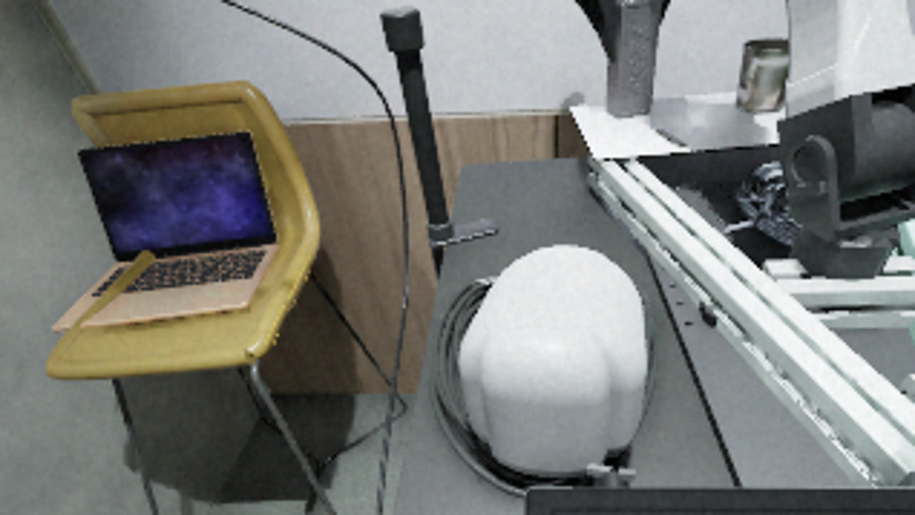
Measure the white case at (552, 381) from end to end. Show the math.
Physical span ~ 14.7 cm
Edge pixels: (552, 248), (552, 477)
Apparent span = 477 - 248 = 229 px
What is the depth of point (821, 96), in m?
0.317
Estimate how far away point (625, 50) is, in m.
0.559
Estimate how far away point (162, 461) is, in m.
1.167
